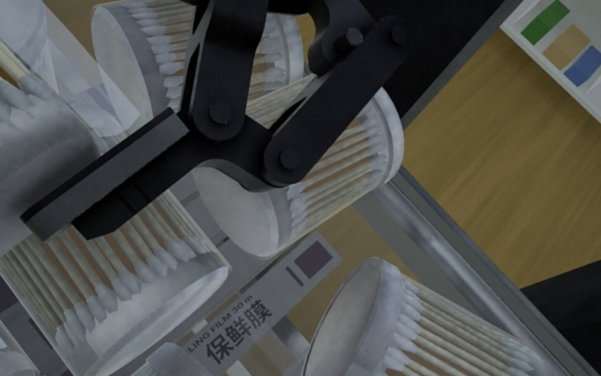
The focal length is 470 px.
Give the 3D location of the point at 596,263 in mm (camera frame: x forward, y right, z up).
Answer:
(643, 407, -104)

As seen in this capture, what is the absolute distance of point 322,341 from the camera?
0.18 metres

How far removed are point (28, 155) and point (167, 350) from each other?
0.07 metres

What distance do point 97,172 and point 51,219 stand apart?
1.3 cm

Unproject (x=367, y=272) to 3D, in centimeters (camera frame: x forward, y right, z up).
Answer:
(17.6, 2.5, -3.2)

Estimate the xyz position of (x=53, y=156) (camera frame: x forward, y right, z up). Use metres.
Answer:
(0.090, -0.048, 0.006)

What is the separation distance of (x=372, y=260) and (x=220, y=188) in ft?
0.21

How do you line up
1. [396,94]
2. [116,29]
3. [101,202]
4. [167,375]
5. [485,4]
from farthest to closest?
[396,94], [485,4], [116,29], [167,375], [101,202]

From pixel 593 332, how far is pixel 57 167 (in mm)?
614

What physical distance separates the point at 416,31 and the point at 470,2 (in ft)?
0.21

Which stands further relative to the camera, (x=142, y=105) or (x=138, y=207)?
(x=142, y=105)

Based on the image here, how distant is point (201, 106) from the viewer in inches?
4.11

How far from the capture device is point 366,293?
0.16 m

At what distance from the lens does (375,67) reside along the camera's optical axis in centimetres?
12.5

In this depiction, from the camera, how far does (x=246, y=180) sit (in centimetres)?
12.1

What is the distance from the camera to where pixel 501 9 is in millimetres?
445

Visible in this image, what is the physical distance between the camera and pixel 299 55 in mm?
200

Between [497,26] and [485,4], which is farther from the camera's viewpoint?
[497,26]

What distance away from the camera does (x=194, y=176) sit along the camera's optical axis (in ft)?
0.64

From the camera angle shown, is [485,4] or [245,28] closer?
[245,28]

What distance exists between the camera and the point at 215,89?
0.11 meters

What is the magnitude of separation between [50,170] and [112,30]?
9.3cm

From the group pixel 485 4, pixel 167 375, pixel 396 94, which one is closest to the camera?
pixel 167 375
